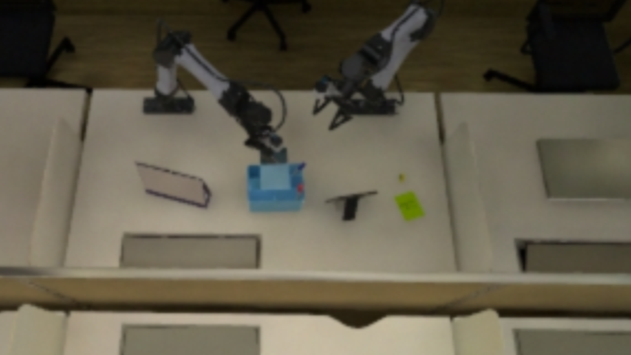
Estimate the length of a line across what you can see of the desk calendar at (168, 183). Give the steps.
Real size ≈ 26.1 cm
Opposite edges: (139, 175), (209, 196)
Apparent size = √((209 - 139)² + (196 - 175)²) = 73 px
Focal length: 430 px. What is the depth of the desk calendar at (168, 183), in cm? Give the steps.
Depth = focal length · real size / apparent size = 430 · 26.1 / 73 = 153.7 cm
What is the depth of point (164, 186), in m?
1.53
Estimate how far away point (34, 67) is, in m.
2.38
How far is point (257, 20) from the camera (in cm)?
306.1
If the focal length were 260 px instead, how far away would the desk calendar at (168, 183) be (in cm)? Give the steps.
Depth = focal length · real size / apparent size = 260 · 26.1 / 73 = 93.0 cm
